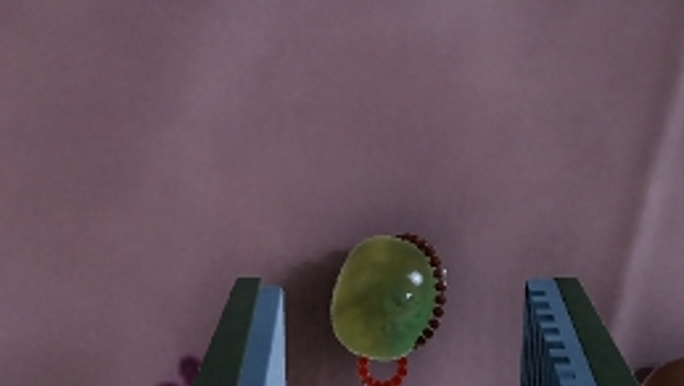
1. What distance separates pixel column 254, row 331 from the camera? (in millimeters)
145 mm.
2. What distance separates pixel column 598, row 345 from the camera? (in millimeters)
139 mm.
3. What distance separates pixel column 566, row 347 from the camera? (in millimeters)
139 mm.
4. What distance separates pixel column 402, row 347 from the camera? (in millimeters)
169 mm.
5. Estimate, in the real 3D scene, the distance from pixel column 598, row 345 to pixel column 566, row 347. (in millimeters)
approx 4 mm
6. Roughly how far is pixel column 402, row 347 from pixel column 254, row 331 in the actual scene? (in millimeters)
Around 31 mm, point to point.
